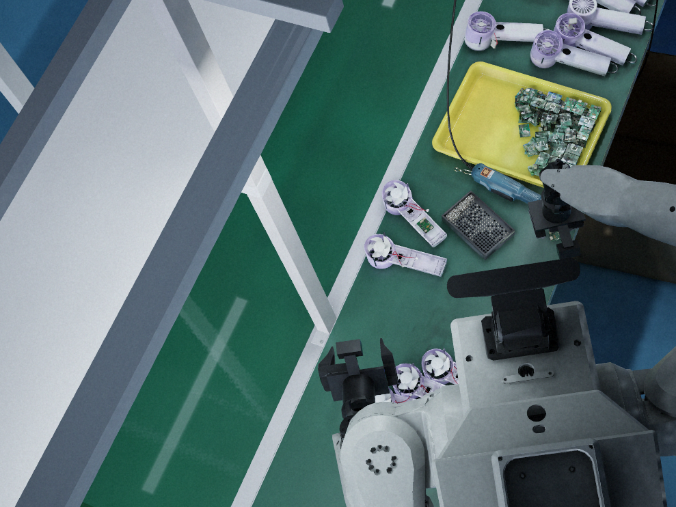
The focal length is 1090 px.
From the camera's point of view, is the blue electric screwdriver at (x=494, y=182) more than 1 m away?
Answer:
Yes
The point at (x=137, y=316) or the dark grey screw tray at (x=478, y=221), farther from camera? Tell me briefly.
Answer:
It would be the dark grey screw tray at (x=478, y=221).
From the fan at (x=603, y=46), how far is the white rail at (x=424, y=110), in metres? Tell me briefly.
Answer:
It's about 0.42 m.
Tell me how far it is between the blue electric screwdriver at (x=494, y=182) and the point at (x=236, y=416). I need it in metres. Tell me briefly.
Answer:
That's roughly 0.74 m.
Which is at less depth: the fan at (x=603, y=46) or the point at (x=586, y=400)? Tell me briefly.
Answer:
That's the point at (x=586, y=400).
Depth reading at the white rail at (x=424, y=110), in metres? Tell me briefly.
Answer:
2.48 m or so.
